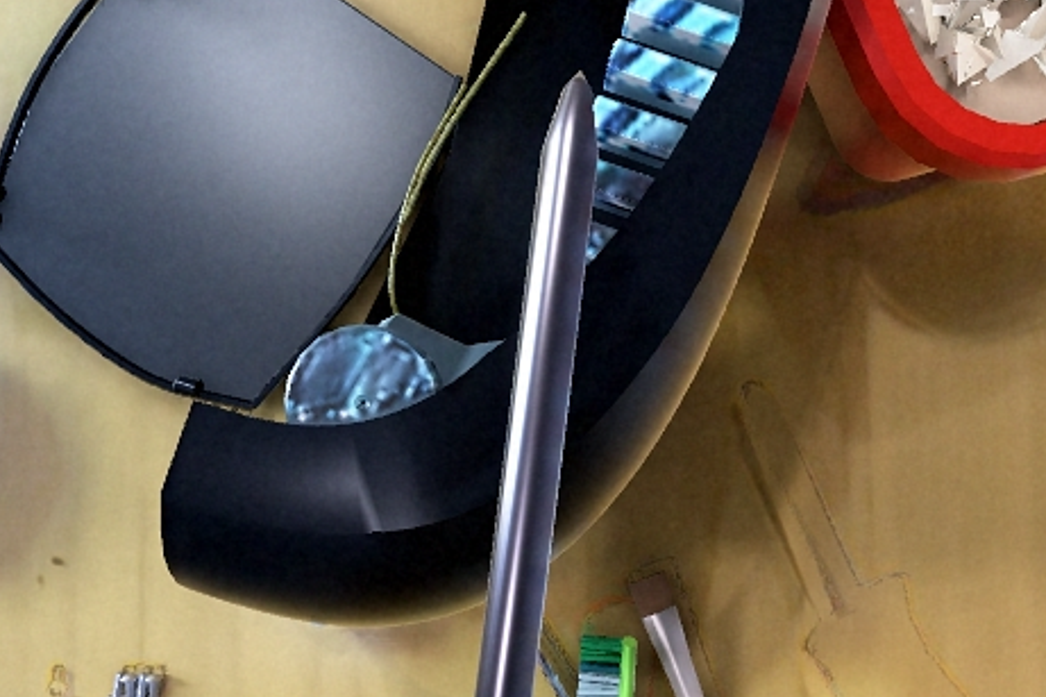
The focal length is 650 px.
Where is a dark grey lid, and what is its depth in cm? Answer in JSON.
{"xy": [209, 248], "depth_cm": 23.7}
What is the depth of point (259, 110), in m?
0.24
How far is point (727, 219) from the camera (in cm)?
12.5
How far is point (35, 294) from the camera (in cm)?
23.4
